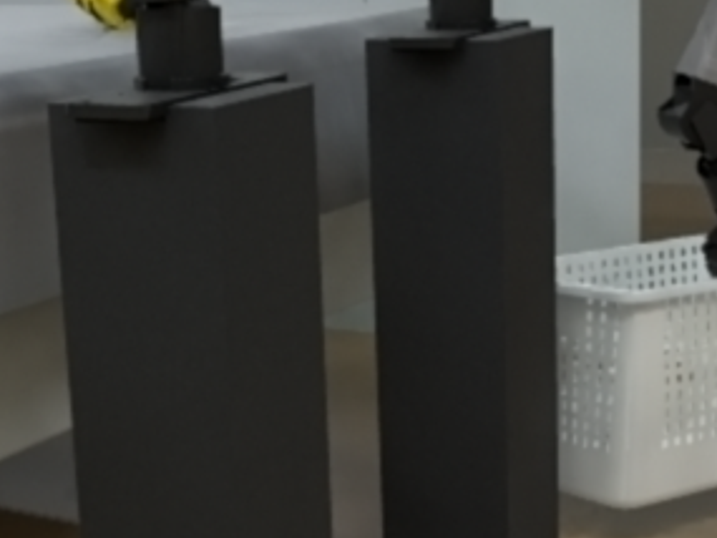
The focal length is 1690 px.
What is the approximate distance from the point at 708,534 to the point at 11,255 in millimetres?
868

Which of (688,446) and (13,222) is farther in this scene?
(688,446)

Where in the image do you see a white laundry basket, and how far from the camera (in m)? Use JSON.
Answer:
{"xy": [657, 421], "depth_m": 1.776}

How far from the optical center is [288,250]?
1235mm

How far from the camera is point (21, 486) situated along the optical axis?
2.075 m

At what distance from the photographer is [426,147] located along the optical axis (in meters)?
1.622

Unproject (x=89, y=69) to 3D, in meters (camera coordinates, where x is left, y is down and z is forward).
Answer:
(0.237, -0.176, 1.478)

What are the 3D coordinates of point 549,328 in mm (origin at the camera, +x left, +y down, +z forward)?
(-196, 61, 1733)

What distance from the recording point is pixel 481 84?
1582 mm

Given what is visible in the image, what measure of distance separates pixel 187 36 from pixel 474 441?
0.629m

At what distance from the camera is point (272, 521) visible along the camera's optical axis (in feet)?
4.074

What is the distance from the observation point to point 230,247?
1162 mm

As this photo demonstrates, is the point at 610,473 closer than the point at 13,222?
No

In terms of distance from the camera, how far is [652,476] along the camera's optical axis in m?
1.788

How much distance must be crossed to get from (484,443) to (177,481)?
516 mm

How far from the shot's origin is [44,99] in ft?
4.600

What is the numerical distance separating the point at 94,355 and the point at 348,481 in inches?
34.33
